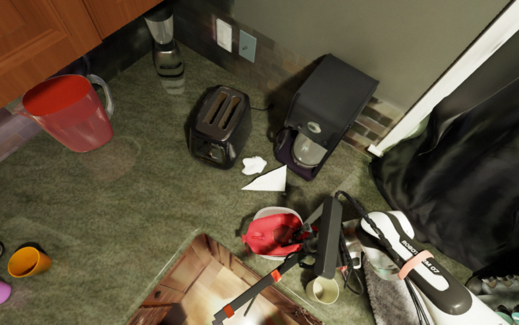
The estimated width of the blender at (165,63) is 11.7 cm.
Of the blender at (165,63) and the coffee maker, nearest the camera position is the coffee maker.
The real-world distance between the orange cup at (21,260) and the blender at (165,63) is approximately 84.3 cm.
